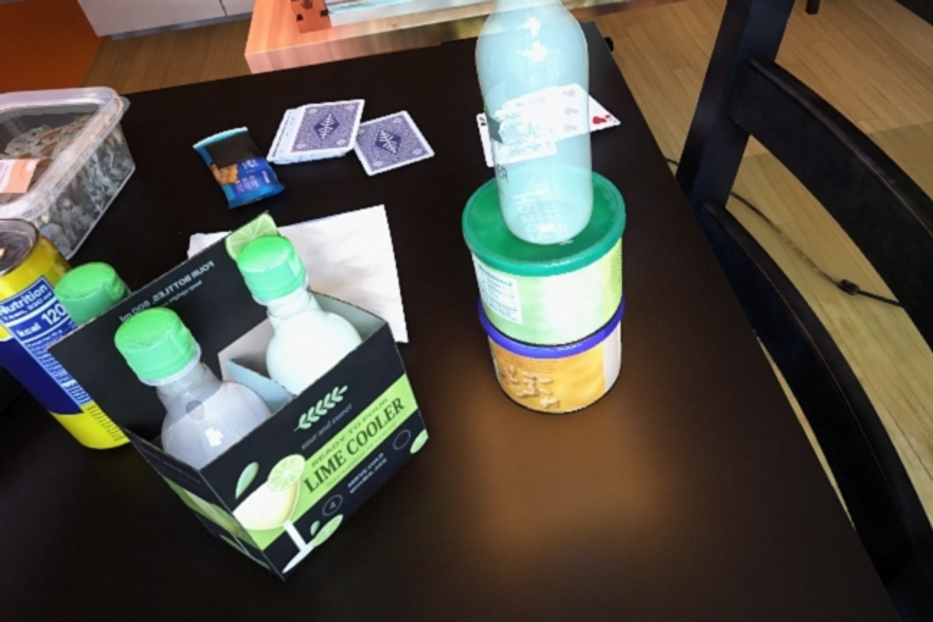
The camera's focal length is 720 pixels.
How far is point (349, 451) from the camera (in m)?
0.380
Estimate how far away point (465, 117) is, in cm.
69.5
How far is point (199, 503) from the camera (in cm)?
35.6
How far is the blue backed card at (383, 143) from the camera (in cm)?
67.7
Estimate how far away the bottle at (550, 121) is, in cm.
32.8
